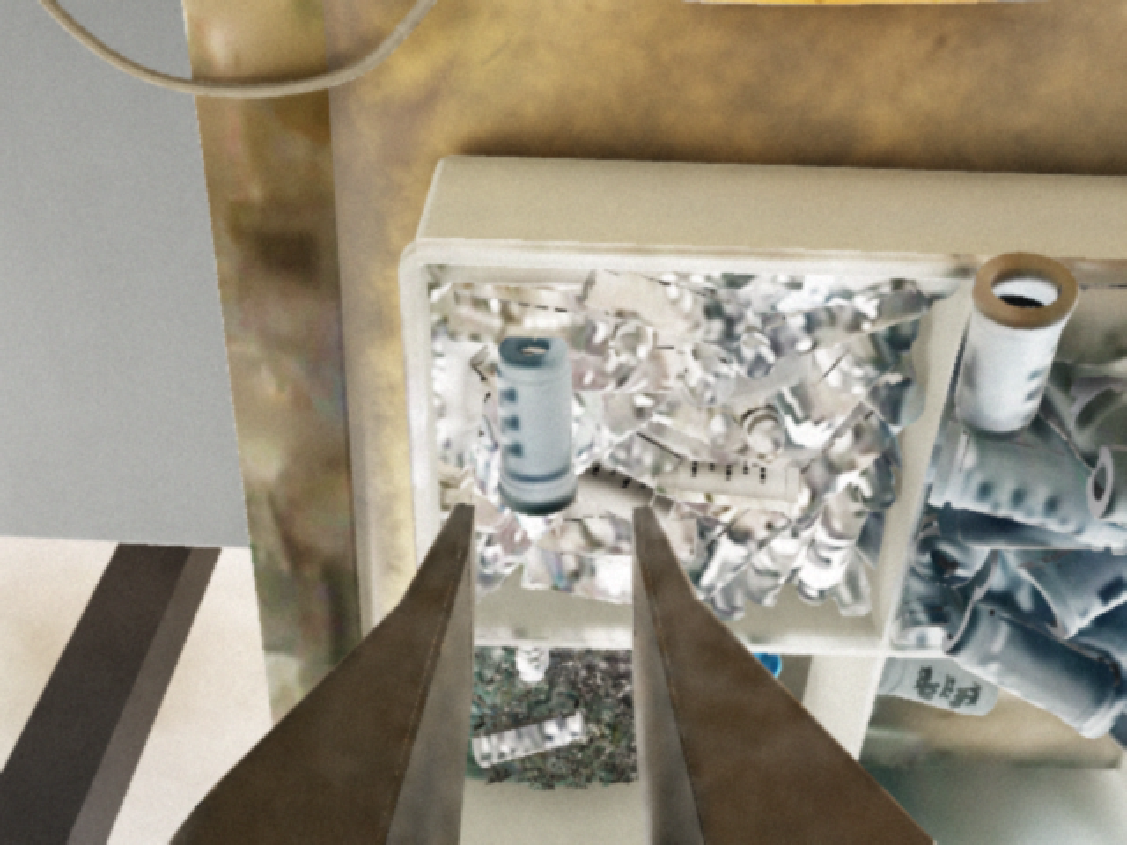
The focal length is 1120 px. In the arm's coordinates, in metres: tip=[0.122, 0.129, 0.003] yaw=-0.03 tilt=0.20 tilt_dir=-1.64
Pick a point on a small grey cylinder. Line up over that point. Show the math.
Small grey cylinder: at (537, 483)
Spot straight below the gripper: (558, 476)
Gap right in the image ≈ -0.004 m
Gap up in the image ≈ 0.000 m
Image right, in the arm's axes = (cos(yaw), sin(yaw)) = (cos(-0.03), sin(-0.03)) = (1.000, -0.030)
Image up, in the arm's axes = (-sin(yaw), cos(yaw)) = (0.030, 1.000)
Move = gap right × image right + gap up × image up = -0.004 × (1.000, -0.030) + 0.000 × (0.030, 1.000) = (-0.004, 0.000) m
Target = tip + move = (0.122, 0.129) + (-0.004, 0.000) = (0.118, 0.129) m
Distance to move = √((-0.004)² + 0.000²) = 0.004 m
Lined up before the move (within 0.02 m)? 0.004 < 0.02, so yes
